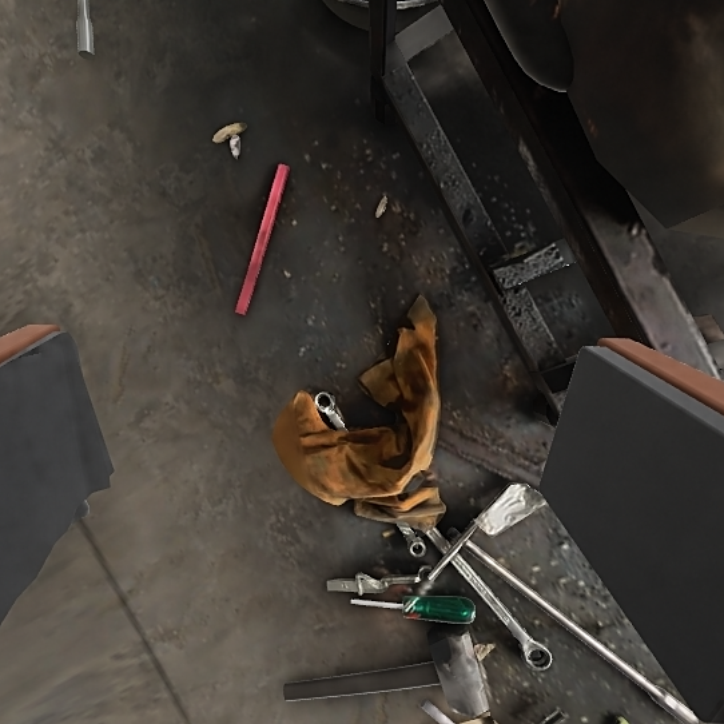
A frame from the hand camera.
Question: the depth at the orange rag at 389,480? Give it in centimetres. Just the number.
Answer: 46.3

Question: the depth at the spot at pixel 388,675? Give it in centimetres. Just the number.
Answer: 48.0

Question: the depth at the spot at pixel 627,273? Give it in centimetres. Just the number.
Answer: 23.7

